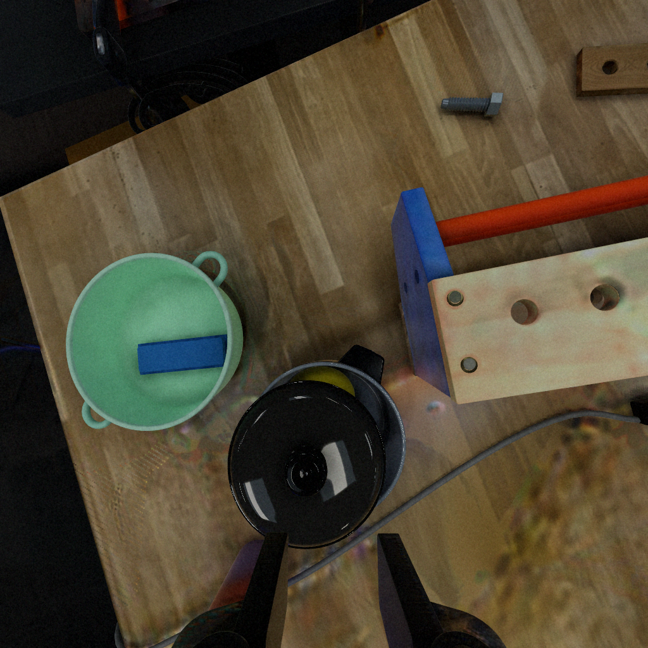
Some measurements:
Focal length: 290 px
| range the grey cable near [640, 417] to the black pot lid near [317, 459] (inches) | 11.2 |
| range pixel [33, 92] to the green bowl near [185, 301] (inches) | 11.5 |
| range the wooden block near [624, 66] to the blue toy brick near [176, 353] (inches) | 19.5 |
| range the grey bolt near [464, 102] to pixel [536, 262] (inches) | 8.3 |
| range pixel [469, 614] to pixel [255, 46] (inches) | 24.3 |
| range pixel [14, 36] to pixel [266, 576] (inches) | 22.6 |
